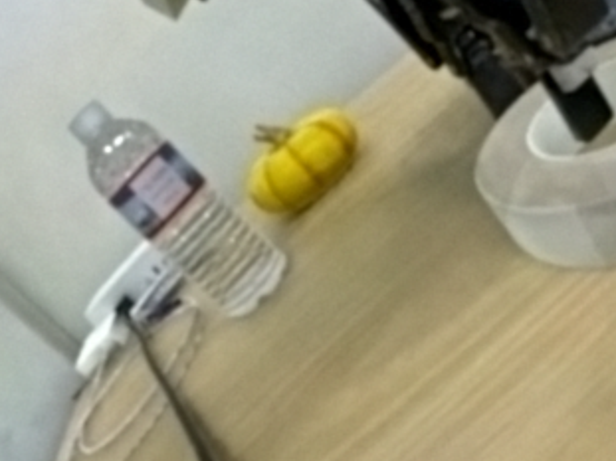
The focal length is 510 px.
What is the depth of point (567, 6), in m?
0.138
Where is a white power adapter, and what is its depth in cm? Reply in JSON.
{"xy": [115, 333], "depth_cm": 59.8}
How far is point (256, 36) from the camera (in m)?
0.678
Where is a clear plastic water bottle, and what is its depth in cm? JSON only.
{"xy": [212, 236], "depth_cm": 33.4}
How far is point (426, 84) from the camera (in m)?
0.495
